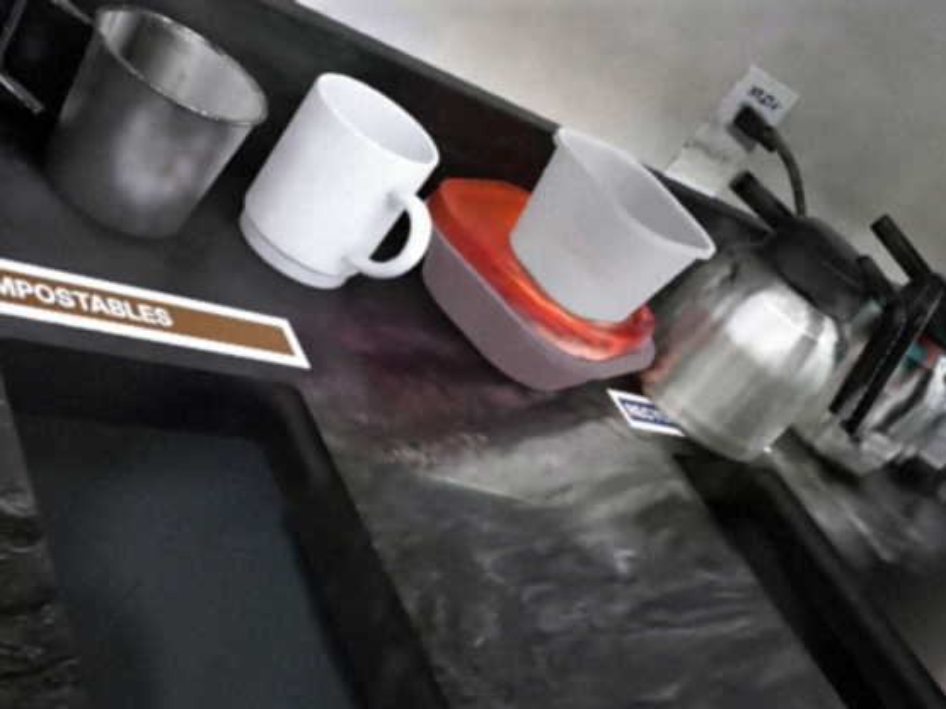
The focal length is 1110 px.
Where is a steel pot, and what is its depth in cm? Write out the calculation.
Pixel: (723, 329)
Edge pixels: (702, 447), (832, 228)
Size in the image = √((832 - 702)² + (447 - 228)²) = 255 px
Actual size ≈ 17.5 cm
Depth = focal length · actual size / size in the image = 1110 · 17.5 / 255 = 76.2 cm
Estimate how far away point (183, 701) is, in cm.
75.0
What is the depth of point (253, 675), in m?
0.705
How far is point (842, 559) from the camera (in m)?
0.811
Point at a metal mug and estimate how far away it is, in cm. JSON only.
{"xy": [154, 101], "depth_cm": 49.3}
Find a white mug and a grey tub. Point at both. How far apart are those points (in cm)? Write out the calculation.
White mug: at (324, 220), depth ≈ 58.5 cm
Grey tub: at (604, 219), depth ≈ 64.4 cm
Difference across the image ≈ 15.2 cm
Depth difference = 64.4 - 58.5 = 5.9 cm
Total distance = √(difference across the image² + depth difference²) = √(15.2² + 5.9²) = 16.3 cm
